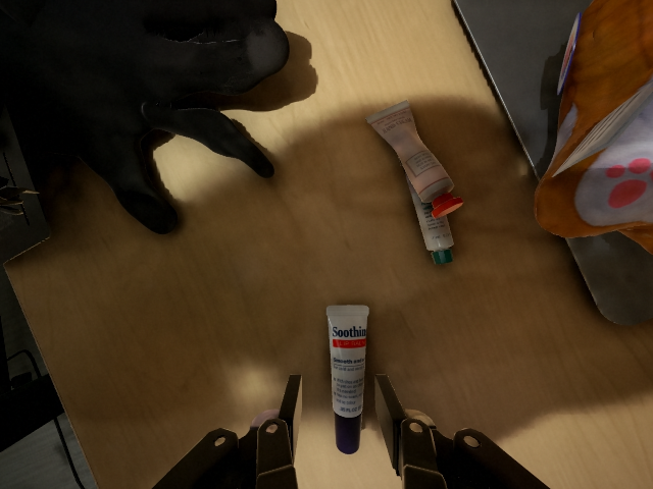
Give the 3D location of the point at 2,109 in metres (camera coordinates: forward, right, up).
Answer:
(0.127, -0.187, 0.078)

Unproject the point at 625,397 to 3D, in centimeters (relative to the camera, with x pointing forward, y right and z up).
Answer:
(14.1, 19.2, -9.8)

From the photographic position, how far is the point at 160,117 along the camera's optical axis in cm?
13.0

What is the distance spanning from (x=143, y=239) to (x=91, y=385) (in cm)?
10.7

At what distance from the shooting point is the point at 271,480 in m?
0.064

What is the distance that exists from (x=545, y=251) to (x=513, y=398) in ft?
0.323

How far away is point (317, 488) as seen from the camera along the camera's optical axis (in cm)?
14.8

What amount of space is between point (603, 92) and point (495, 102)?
5.4 cm

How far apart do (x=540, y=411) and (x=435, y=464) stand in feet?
0.423

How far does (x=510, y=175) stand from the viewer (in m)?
0.144

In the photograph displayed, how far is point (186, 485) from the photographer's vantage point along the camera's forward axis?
67mm

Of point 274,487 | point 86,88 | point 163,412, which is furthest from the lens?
point 163,412

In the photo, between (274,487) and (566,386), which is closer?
(274,487)

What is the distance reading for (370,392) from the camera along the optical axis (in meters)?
0.147

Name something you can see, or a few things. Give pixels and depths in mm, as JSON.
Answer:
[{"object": "white tube", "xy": [345, 319], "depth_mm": 141}]

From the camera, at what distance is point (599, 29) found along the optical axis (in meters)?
0.092

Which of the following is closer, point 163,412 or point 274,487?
point 274,487

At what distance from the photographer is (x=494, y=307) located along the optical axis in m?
0.144
